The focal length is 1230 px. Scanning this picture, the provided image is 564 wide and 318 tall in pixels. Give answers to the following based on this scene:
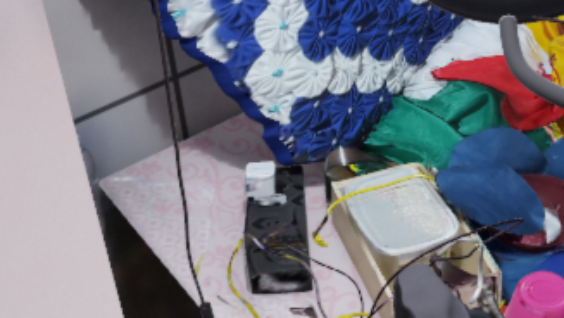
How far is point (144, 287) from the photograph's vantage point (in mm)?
1674

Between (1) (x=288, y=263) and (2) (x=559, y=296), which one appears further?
(1) (x=288, y=263)

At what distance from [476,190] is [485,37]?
224 mm

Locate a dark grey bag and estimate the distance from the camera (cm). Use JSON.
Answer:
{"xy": [432, 315], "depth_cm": 98.6}

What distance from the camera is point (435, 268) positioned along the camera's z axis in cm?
120.2

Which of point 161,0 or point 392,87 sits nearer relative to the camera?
point 161,0

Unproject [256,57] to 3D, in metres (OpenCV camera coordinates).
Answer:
(-0.028, -0.108, 1.316)

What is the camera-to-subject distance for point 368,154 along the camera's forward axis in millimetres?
1410

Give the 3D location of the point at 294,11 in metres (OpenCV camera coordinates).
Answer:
(0.013, -0.156, 1.305)

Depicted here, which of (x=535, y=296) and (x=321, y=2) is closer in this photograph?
(x=535, y=296)

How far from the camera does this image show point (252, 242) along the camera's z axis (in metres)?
1.355

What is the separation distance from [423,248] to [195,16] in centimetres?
33.7

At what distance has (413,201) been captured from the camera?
1319 mm

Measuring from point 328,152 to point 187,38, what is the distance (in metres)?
0.219

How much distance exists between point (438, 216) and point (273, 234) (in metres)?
0.188

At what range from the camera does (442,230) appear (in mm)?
1281

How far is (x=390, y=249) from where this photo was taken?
1.262 m

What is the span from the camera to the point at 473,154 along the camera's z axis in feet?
4.570
